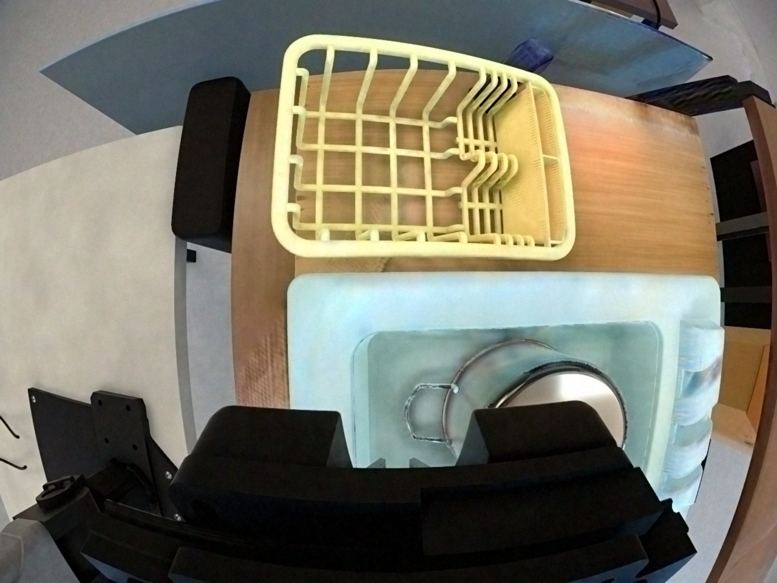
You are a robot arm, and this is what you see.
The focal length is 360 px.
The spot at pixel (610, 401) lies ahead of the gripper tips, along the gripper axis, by 9 mm.
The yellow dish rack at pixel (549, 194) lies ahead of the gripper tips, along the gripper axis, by 119 mm.
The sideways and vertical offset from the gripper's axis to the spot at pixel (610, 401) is 103 mm right and 22 mm up.
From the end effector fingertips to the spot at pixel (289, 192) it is 201 mm.
